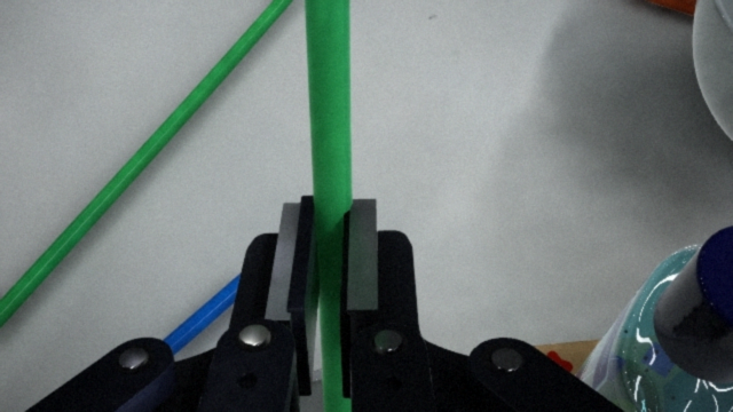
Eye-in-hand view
What forward distance along the tool axis separates the fingertips from the green stick at (93, 212)? No need to be exact. Reply in plain English.
Answer:
Around 15 cm to go.
how much left or right till im lined up with the green stick at (93, 212)
No need to be exact. Reply in plain English.
Answer:
Close to 12 cm left.
does the gripper need to shift right to line up with the blue cylinder
Answer:
no
